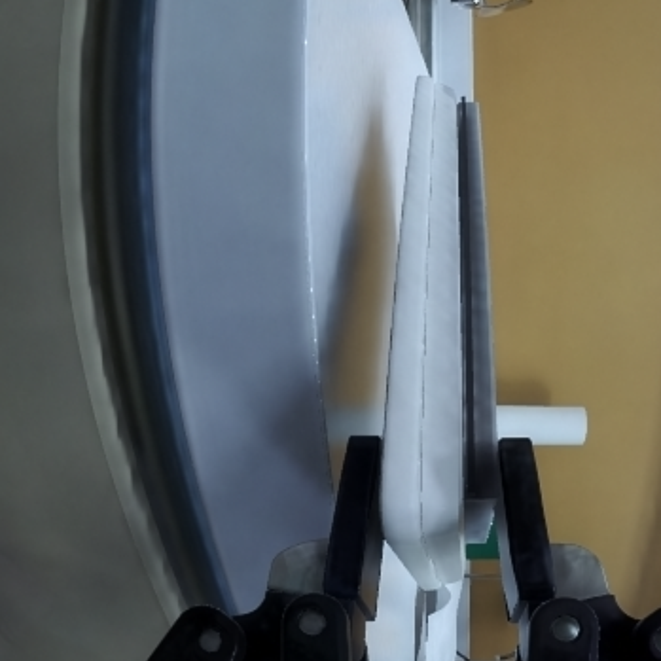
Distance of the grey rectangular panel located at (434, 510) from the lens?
Around 3.8 inches.
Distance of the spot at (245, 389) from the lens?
Around 5.7 inches.
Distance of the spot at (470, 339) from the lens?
Around 4.9 inches.
